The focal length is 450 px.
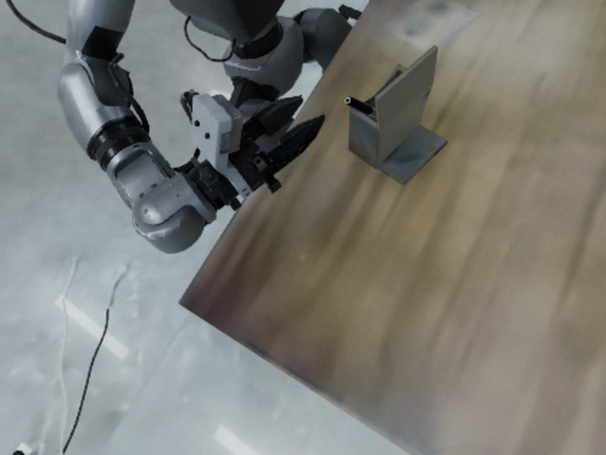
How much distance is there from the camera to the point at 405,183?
567 millimetres

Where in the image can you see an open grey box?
(401,154)

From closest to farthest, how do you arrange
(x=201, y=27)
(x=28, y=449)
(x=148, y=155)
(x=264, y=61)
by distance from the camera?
(x=148, y=155)
(x=201, y=27)
(x=264, y=61)
(x=28, y=449)

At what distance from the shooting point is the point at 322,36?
2.646 ft

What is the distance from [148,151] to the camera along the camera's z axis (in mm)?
451

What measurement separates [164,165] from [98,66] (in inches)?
5.42

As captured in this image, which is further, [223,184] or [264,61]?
[264,61]

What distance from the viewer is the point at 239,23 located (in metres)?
0.61

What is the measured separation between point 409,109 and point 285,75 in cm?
31.9

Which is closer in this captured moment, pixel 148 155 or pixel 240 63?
pixel 148 155

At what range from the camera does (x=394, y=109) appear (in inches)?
18.95

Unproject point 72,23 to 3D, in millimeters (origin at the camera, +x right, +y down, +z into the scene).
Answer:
(-244, -216, 437)

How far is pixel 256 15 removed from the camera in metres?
0.62

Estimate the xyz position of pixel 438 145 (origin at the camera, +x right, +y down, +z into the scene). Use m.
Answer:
(0.166, -0.102, 0.573)

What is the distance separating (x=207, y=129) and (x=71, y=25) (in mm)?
218

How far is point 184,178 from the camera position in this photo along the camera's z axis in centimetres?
42.0

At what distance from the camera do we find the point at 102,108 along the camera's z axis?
44.6 centimetres

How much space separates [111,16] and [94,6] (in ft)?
0.06
